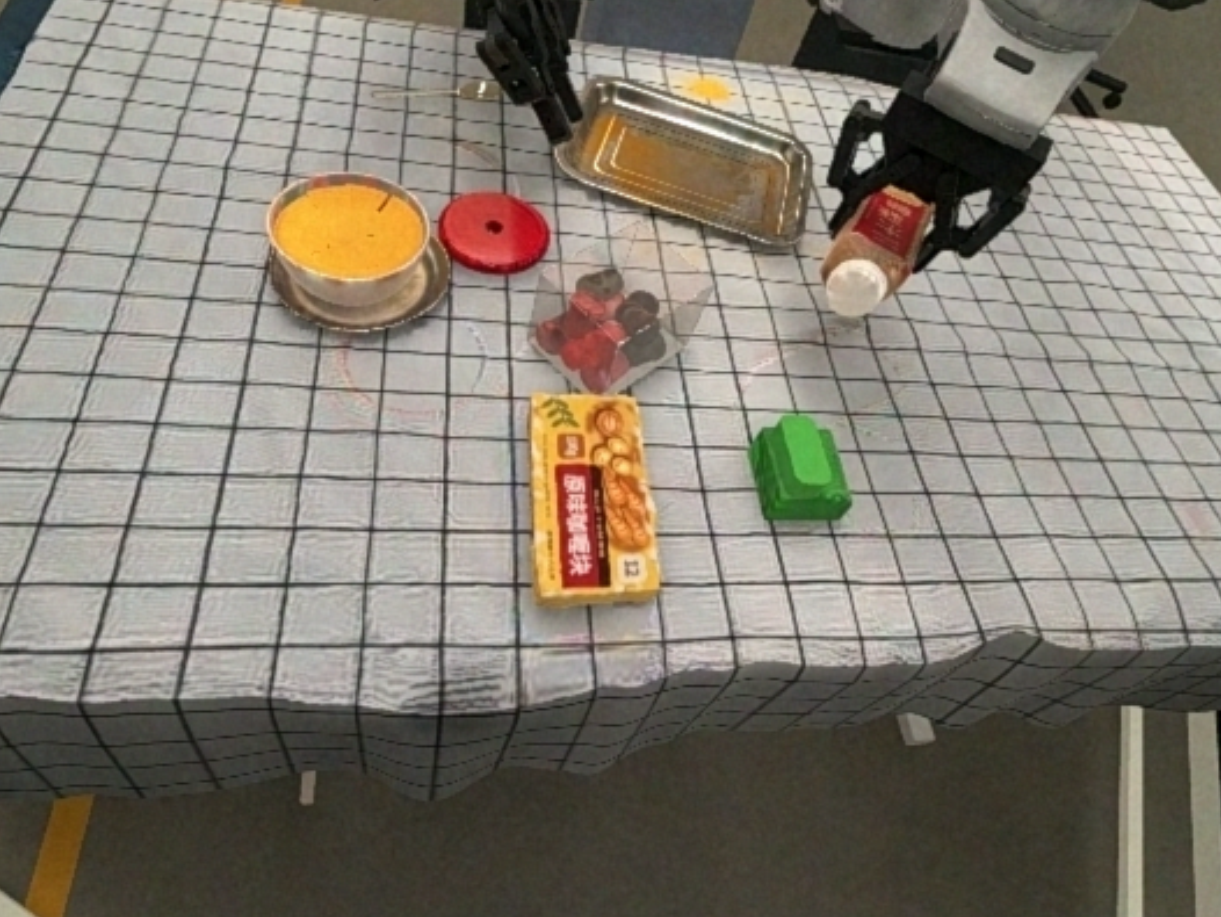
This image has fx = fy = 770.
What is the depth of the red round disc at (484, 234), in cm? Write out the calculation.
Real size ≈ 9.9 cm
Edges: (436, 234), (550, 234)
Size in pixels = 550 − 436 = 114 px
Depth = focal length × real size ÷ size in pixels = 770 × 9.9 ÷ 114 = 66.9 cm
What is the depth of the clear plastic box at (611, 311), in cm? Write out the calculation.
Real size ≈ 13.4 cm
Edges: (555, 368), (675, 248)
Size in pixels = √((675 − 555)² + (368 − 248)²) = 170 px
Depth = focal length × real size ÷ size in pixels = 770 × 13.4 ÷ 170 = 60.7 cm
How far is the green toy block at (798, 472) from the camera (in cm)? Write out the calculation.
Real size ≈ 8.0 cm
Edges: (785, 415), (810, 519)
Size in pixels = √((810 − 785)² + (519 − 415)²) = 107 px
Depth = focal length × real size ÷ size in pixels = 770 × 8.0 ÷ 107 = 57.6 cm
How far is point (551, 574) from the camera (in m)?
0.493
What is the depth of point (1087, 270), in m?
0.853
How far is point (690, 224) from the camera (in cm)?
75.5
